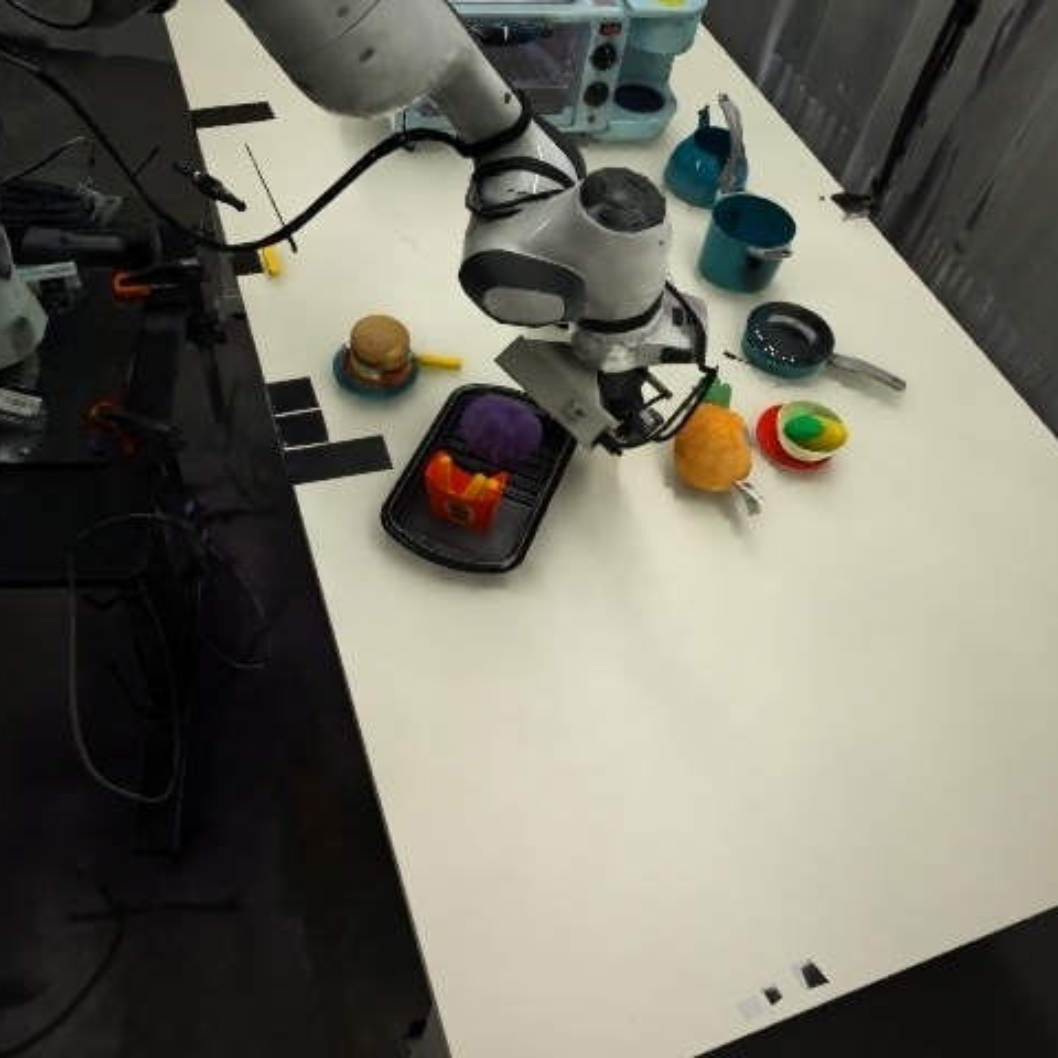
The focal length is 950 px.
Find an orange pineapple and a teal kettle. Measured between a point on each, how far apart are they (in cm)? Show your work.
Orange pineapple: at (724, 435), depth ≈ 99.8 cm
Teal kettle: at (713, 146), depth ≈ 141.0 cm
Gap across the image ≈ 47.7 cm
Depth gap = 141.0 − 99.8 = 41.2 cm
Total distance = √(gap across the image² + depth gap²) = √(47.7² + 41.2²) = 63.0 cm
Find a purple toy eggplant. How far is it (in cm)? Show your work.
Pixel: (492, 437)
Edge pixels: (472, 401), (527, 456)
Size in the image = √((527 − 472)² + (456 − 401)²) = 78 px
Actual size ≈ 8.3 cm
Distance = focal length × actual size ÷ size in the image = 950 × 8.3 ÷ 78 = 101.1 cm
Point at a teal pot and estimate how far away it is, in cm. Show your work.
Pixel: (748, 241)
Edge pixels: (734, 293), (762, 196)
Size in the image = √((762 − 734)² + (293 − 196)²) = 101 px
Actual size ≈ 13.7 cm
Distance = focal length × actual size ÷ size in the image = 950 × 13.7 ÷ 101 = 128.9 cm
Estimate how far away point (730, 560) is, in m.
1.007
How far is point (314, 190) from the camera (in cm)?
128.9
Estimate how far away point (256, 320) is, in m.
1.130
